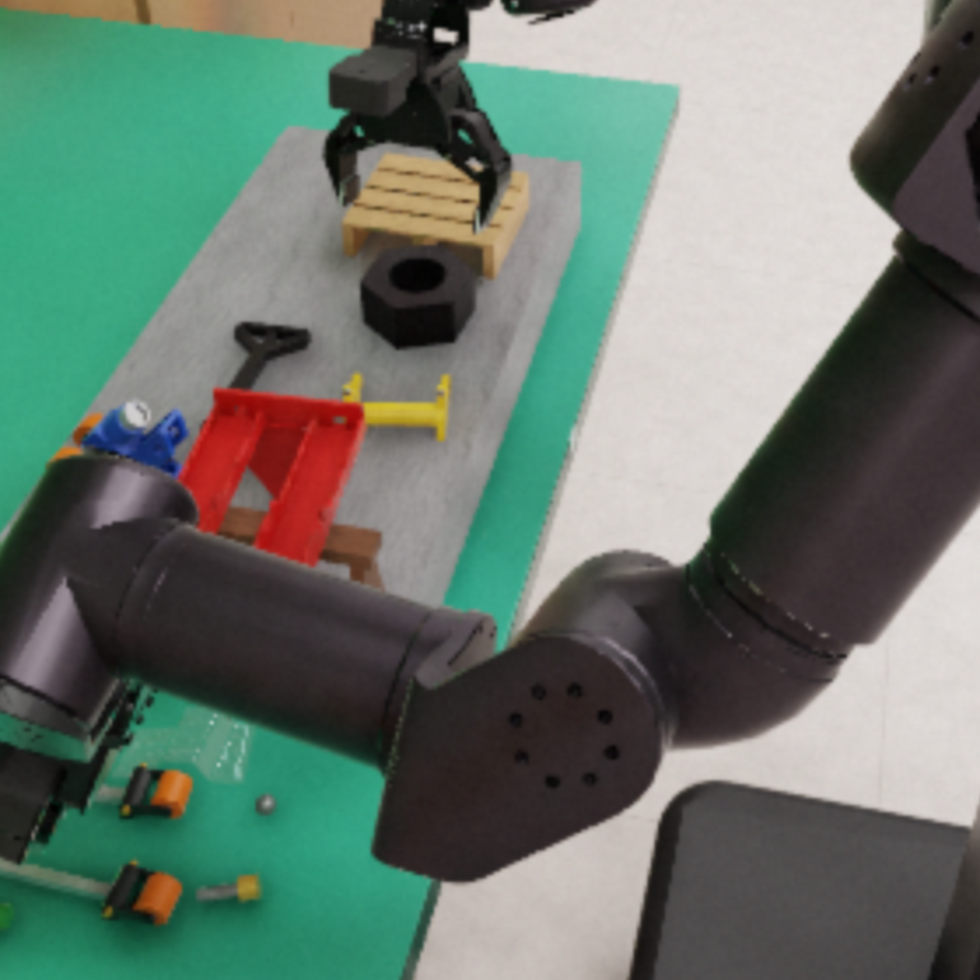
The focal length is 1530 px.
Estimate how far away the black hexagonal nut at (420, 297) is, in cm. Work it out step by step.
Actual span ~ 9.6 cm
Edge pixels: (361, 297), (475, 297)
Span in the image = 475 - 361 = 114 px
Distance from the camera = focal length * actual span / span in the image = 1530 * 9.6 / 114 = 128.8 cm
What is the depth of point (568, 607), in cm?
62.5
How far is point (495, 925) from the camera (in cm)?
183.4
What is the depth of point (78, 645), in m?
0.679
